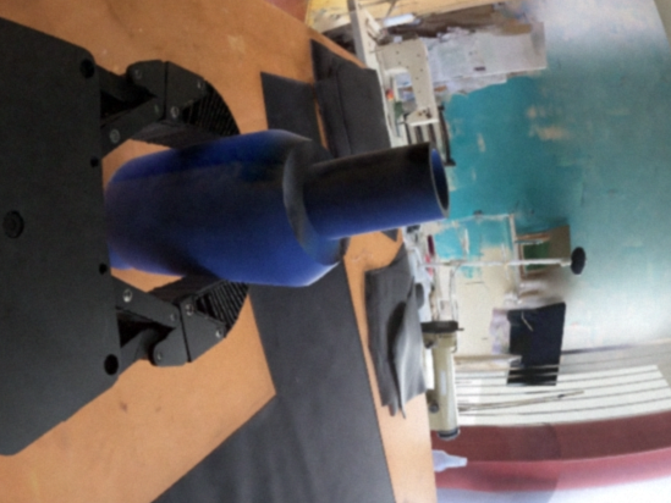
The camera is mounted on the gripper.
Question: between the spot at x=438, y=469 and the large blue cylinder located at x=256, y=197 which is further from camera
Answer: the spot at x=438, y=469

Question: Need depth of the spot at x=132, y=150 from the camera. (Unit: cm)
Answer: 26.8 cm

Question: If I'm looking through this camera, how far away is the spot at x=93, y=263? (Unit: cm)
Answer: 6.8 cm

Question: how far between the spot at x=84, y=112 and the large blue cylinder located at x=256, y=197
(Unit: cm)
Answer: 6.5 cm

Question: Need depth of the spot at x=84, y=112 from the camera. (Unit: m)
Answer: 0.063 m

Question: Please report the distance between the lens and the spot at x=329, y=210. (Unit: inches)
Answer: 4.9 in

